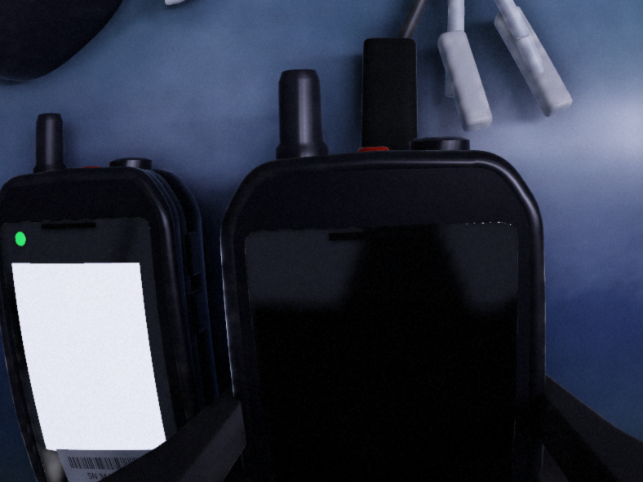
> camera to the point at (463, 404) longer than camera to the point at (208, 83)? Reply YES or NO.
NO.
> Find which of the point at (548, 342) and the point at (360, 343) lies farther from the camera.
point at (548, 342)
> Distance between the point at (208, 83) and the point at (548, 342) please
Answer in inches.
4.6
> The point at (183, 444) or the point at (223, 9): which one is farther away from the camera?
point at (223, 9)
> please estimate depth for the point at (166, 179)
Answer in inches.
5.1
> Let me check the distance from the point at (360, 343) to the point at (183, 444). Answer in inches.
1.3
